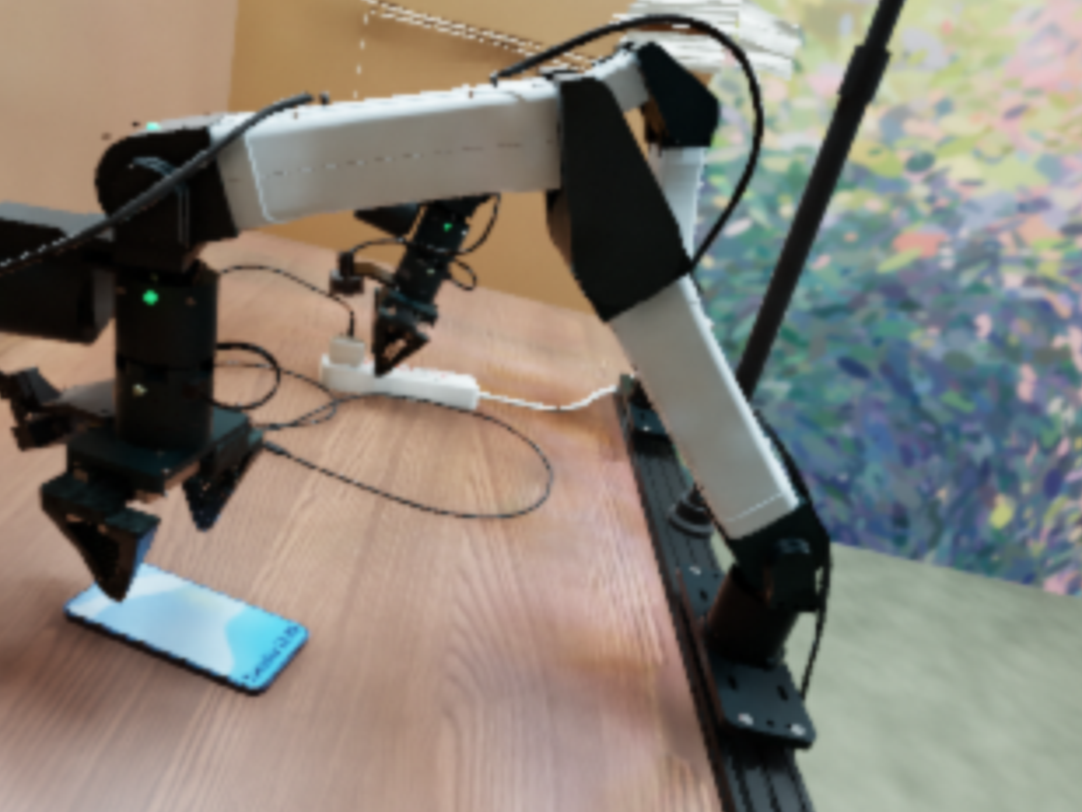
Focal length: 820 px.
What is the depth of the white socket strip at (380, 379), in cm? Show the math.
Physical size: about 20.3 cm
Endpoints: (319, 371), (479, 393)
Apparent size = sqrt((479 - 319)^2 + (393 - 371)^2) = 162 px
Distance = focal length * physical size / apparent size = 820 * 20.3 / 162 = 102.8 cm
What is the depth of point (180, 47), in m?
1.221
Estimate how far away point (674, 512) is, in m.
0.879
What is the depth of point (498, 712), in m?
0.594
